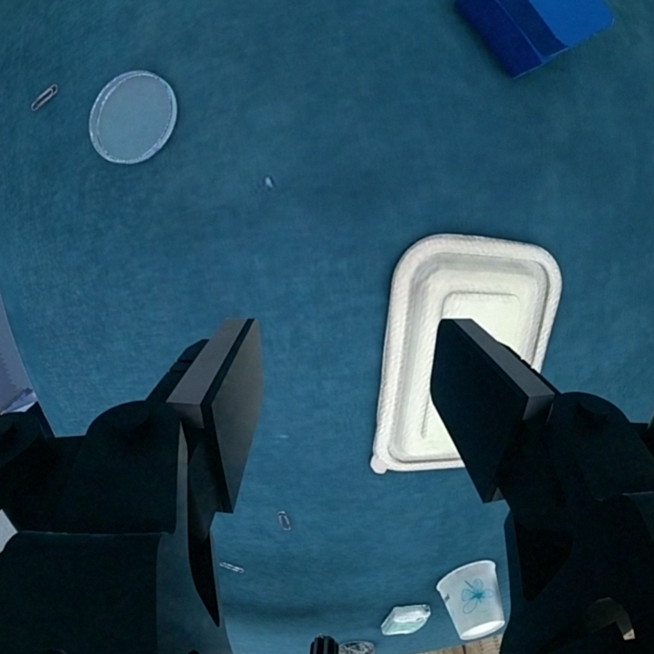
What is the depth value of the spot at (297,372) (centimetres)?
The depth is 23.9 cm.

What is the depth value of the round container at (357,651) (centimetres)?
The depth is 40.6 cm.

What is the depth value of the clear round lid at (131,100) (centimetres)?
The depth is 16.9 cm.

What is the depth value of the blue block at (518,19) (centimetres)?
The depth is 12.2 cm.

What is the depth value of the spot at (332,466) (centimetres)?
The depth is 27.0 cm.

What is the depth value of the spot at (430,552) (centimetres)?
The depth is 32.3 cm.

